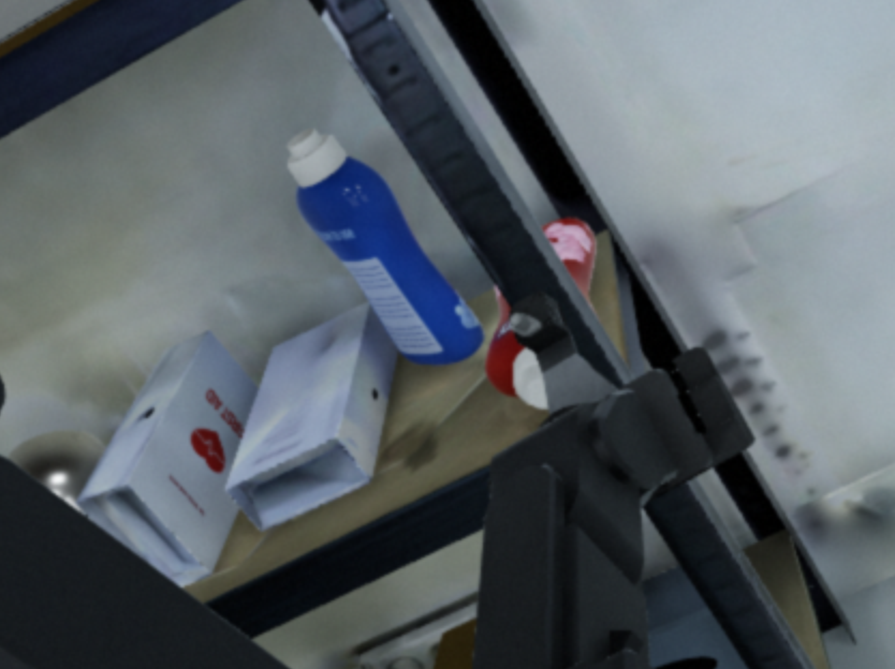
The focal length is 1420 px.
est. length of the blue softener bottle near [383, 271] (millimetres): 198
